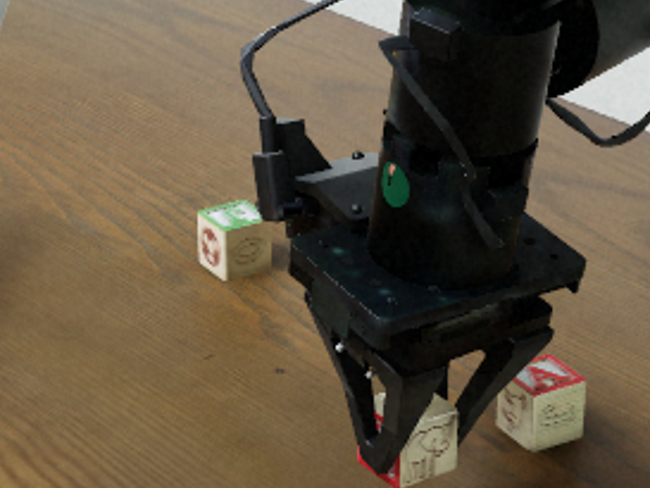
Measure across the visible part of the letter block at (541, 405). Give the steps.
Physical size ~ 4.4 cm
Endpoints: (541, 357), (541, 449)
Apparent size = 449 - 357 = 92 px
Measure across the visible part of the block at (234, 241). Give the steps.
Physical size ~ 4.2 cm
Endpoints: (234, 202), (234, 277)
Apparent size = 277 - 202 = 75 px
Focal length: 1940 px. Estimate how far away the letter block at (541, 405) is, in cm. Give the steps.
Distance = focal length * physical size / apparent size = 1940 * 4.4 / 92 = 92.8 cm
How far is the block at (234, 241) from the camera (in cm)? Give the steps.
Distance = focal length * physical size / apparent size = 1940 * 4.2 / 75 = 108.6 cm
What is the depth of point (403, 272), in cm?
73.3
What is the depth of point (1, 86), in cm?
129.2
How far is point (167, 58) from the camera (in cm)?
133.5
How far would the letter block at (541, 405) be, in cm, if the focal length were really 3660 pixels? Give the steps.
Distance = focal length * physical size / apparent size = 3660 * 4.4 / 92 = 175.0 cm
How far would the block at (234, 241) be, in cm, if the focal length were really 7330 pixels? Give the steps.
Distance = focal length * physical size / apparent size = 7330 * 4.2 / 75 = 410.5 cm
